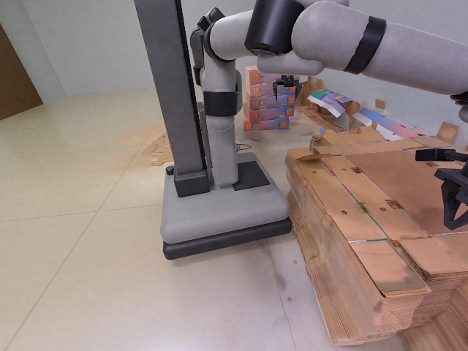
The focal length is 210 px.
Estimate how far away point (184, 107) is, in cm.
67.5
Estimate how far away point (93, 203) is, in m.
1.14
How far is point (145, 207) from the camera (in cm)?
108.2
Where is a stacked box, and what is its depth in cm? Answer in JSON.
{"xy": [272, 113], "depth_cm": 178.5}
